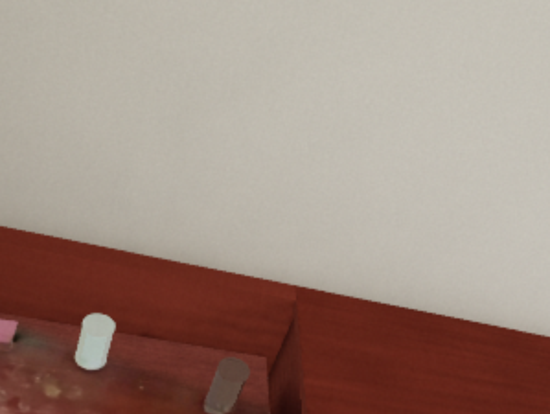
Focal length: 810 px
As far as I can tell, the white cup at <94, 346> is 1.33 m from the camera.
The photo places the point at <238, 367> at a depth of 1.33 m.
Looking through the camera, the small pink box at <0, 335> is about 1.34 m away.
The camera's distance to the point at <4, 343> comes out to 1.33 m.
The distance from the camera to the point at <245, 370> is 1.33 m.
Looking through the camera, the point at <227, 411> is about 1.35 m away.
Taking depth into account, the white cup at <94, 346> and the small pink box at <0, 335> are 0.14 m apart.
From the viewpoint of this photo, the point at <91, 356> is 1.34 m away.
